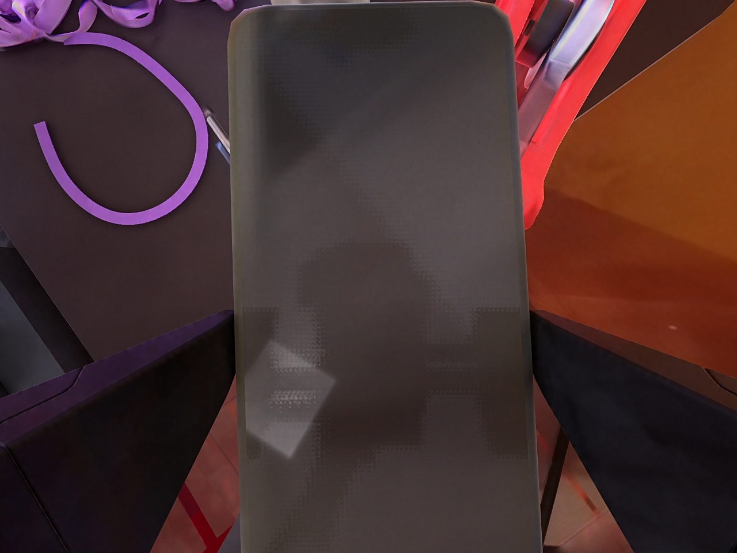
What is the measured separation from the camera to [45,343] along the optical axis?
0.21 m

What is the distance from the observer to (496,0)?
0.665 feet

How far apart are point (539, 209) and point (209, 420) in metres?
0.15

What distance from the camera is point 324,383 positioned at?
0.251 feet

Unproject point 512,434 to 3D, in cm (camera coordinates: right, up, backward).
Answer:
(3.5, -3.9, -7.6)

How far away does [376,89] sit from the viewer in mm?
79

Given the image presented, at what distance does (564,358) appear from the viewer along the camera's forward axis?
0.220 feet

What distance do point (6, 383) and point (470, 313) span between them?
0.992ft

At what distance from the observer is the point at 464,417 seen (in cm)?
7.6

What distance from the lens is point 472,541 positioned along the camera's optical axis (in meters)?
0.08

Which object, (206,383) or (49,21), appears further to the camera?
(49,21)

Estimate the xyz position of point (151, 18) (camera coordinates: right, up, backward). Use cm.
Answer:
(-14.2, 16.9, -20.4)

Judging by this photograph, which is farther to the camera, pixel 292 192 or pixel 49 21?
pixel 49 21

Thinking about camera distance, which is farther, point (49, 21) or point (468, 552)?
point (49, 21)

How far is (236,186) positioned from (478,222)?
0.201 ft

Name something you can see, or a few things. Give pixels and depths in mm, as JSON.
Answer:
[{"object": "dark grey phone", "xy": [380, 280], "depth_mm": 77}]

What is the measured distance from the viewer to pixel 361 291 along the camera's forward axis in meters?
0.08

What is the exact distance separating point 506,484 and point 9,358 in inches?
11.92
